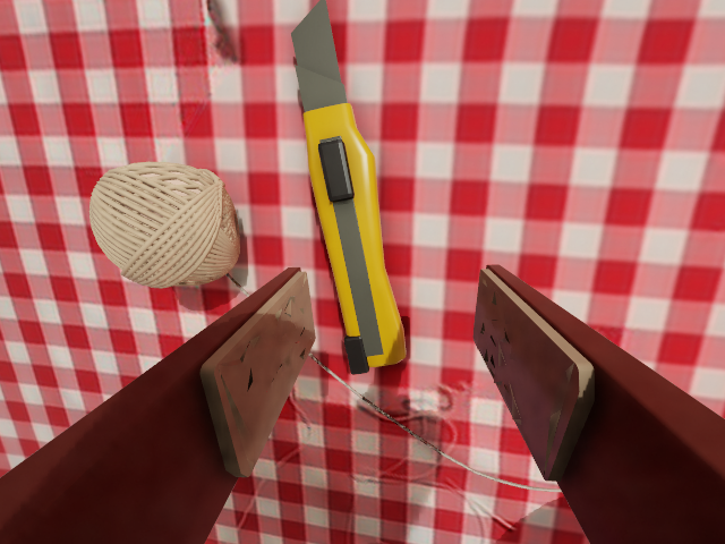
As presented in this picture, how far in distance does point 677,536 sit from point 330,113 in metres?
0.14

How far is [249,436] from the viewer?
0.141ft

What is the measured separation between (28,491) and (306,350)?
4.9cm

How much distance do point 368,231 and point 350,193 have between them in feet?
0.06

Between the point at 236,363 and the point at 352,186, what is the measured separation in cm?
9.4

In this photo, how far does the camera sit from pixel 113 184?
0.328ft

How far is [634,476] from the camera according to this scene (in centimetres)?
2.4

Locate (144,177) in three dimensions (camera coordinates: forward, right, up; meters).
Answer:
(0.103, -0.079, 0.035)

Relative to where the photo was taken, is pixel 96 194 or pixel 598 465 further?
pixel 96 194

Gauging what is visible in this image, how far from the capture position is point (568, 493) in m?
0.03

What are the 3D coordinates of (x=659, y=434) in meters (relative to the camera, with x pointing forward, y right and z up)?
(0.021, 0.029, -0.016)

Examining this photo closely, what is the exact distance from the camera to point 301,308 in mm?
66

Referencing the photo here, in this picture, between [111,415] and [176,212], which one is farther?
[176,212]

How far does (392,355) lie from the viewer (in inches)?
5.08

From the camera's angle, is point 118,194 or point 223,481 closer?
point 223,481

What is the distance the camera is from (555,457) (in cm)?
3.4

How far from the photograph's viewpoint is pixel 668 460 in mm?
21

